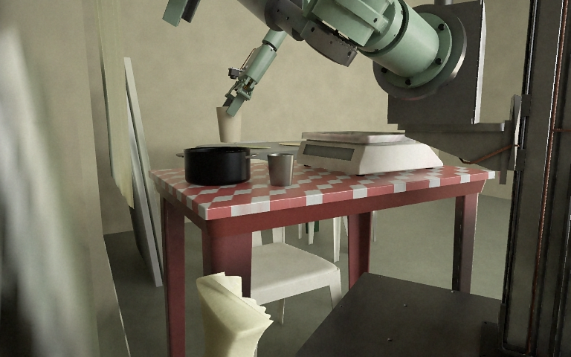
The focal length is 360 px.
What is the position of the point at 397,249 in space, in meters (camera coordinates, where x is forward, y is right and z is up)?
(2.521, 0.786, -0.499)

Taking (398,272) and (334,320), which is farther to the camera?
(398,272)

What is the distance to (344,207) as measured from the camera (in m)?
0.834

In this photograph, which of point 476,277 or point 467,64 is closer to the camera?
point 467,64

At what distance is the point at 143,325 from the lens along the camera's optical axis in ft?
5.261

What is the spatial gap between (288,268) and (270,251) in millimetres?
178

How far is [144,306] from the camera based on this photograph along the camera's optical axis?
1.765 m

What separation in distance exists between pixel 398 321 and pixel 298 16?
0.803 m

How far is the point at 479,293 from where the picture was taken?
1.875 m

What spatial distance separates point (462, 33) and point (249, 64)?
1.682ft

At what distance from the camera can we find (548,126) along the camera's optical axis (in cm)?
68.2

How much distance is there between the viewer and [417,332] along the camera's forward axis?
91.0 cm

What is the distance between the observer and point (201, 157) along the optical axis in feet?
2.813

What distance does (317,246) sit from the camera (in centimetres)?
259.3

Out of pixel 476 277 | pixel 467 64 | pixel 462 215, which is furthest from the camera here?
pixel 476 277

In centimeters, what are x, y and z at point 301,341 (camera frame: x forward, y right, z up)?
(148.1, 6.6, -67.0)

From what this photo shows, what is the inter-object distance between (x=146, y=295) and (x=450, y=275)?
170.5 cm
